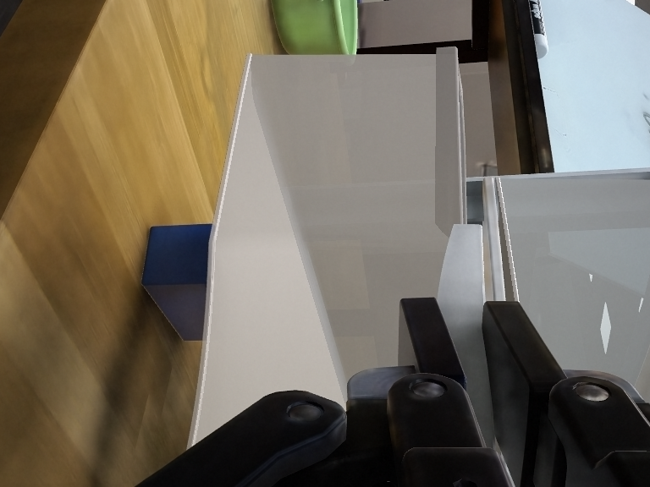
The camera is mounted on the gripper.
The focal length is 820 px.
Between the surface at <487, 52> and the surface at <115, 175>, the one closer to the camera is the surface at <115, 175>.
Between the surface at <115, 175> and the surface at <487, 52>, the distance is 721 mm.
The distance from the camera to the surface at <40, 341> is 255 mm.
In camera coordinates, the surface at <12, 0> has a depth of 1653 mm.
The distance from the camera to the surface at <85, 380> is 286 mm.
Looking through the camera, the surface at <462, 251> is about 184 mm away.
